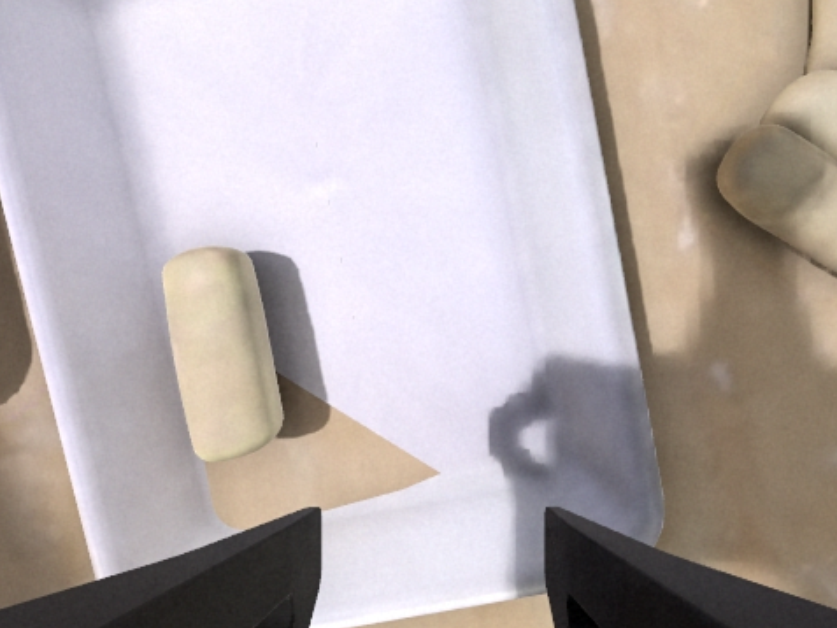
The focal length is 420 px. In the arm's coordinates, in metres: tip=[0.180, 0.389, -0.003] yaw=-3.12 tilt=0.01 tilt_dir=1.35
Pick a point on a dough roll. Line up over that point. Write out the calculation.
Dough roll: at (778, 176)
Going straight down, the gripper lands at: (439, 408)
Gap right in the picture: about 0.102 m
Gap up in the picture: about 0.078 m
Picture right, in the arm's axes = (cos(yaw), sin(yaw)) = (cos(-3.12), sin(-3.12)) = (-1.000, -0.022)
Picture up, in the arm's axes = (-sin(yaw), cos(yaw)) = (0.022, -1.000)
Move = gap right * picture right + gap up * picture up = 0.102 * (-1.000, -0.022) + 0.078 * (0.022, -1.000) = (-0.100, -0.080) m
Goal = tip + move = (0.180, 0.389) + (-0.100, -0.080) = (0.080, 0.309) m
Distance to move = sqrt((-0.100)^2 + (-0.080)^2) = 0.128 m
Already lined up (within 0.02 m)? 0.128 >= 0.02, so no
